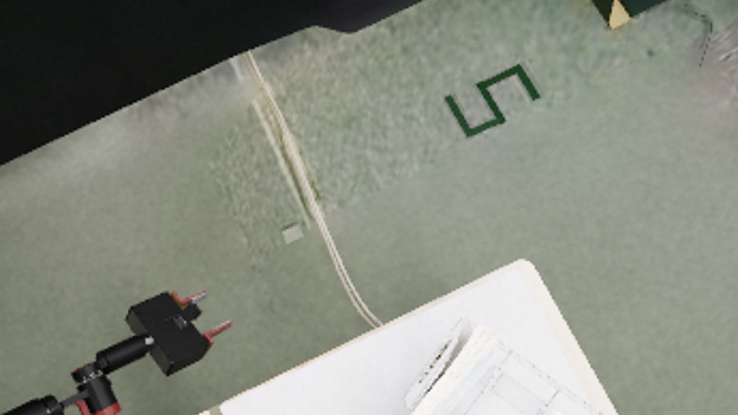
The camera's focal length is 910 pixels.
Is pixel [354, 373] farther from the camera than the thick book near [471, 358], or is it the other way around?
Pixel [354, 373]
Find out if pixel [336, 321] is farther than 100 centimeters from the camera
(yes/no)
Yes
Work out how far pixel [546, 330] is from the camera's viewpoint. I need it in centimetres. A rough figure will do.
136 centimeters
